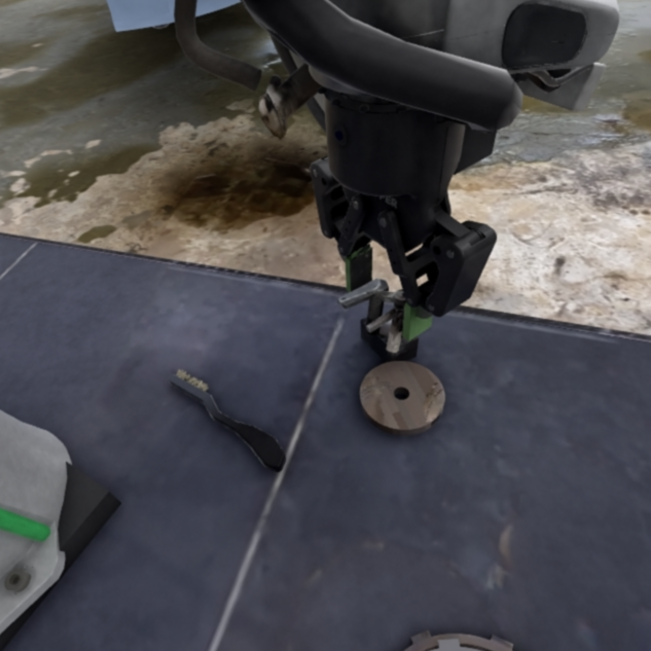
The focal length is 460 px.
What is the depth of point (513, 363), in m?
0.369
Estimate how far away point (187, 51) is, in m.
0.778
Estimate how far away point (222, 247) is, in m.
0.819
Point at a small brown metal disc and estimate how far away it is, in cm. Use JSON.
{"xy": [419, 416], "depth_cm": 34.2}
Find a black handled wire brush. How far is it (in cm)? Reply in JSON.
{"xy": [263, 453], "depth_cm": 34.3}
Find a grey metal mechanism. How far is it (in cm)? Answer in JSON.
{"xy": [373, 326], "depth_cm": 34.6}
